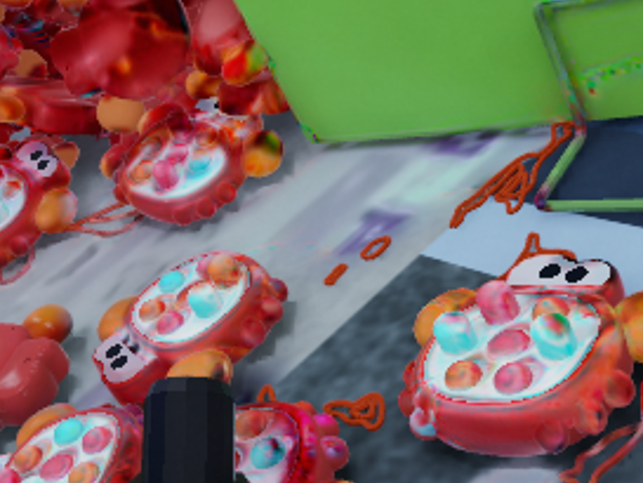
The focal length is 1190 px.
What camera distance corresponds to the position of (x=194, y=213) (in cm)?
70.4

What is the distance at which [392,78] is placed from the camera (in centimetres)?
66.2

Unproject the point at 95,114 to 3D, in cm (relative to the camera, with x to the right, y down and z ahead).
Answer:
(-15.7, -8.8, 82.0)

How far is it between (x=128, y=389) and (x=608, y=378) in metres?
0.235

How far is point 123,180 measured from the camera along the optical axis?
28.56 inches

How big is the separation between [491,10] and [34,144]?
36.3 cm

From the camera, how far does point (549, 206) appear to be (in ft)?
1.830

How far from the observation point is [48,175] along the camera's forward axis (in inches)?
31.16

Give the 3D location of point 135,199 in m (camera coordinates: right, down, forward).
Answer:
(-0.113, -0.026, 0.716)

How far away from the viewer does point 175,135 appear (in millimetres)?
732

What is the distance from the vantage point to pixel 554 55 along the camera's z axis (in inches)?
22.93

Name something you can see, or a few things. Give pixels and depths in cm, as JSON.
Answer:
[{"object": "red crab toy", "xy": [36, 194], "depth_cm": 78.2}]

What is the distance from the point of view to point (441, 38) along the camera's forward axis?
625 mm
